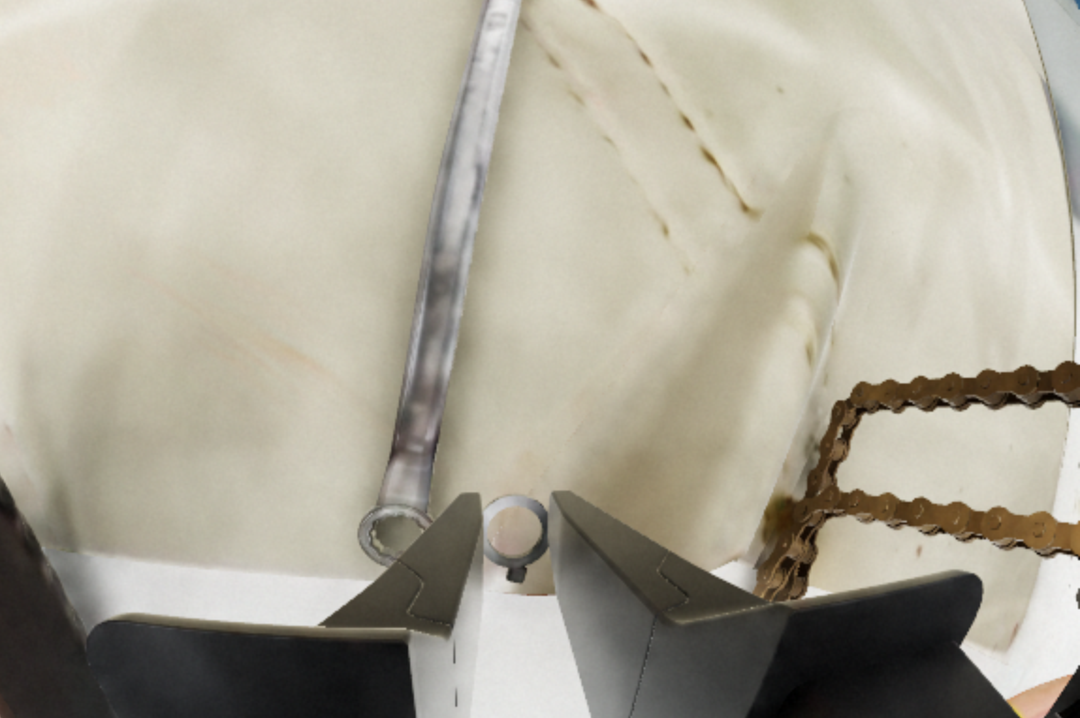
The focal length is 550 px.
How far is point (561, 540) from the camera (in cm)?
9.6
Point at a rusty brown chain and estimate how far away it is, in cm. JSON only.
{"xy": [768, 581], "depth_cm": 16.1}
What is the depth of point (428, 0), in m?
0.147
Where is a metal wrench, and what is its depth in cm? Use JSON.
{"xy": [461, 203], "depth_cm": 13.6}
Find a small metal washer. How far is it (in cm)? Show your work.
Position in the image: (514, 572)
Edges: (516, 494), (516, 582)
Apparent span = 582 - 494 = 88 px
Physical span: about 1.9 cm
Depth = focal length * physical span / apparent span = 550 * 1.9 / 88 = 11.9 cm
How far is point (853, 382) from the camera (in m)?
0.176
